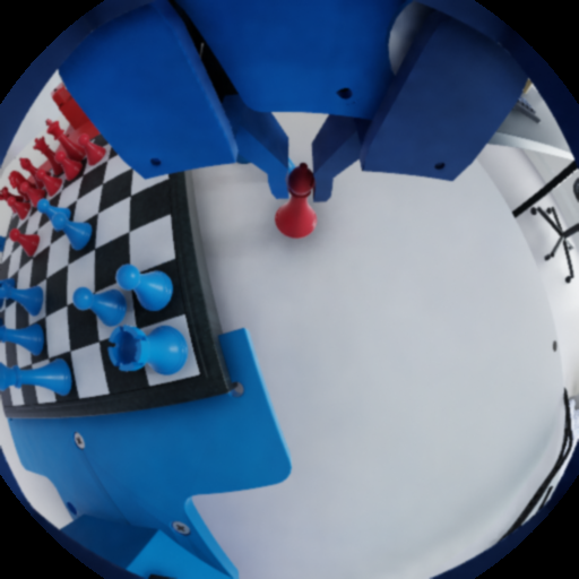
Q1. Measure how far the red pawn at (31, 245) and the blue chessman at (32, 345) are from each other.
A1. roughly 6.4cm

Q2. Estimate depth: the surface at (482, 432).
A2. roughly 7.7cm

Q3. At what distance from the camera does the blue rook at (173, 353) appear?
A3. roughly 6.7cm

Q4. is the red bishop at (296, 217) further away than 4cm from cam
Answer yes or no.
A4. yes

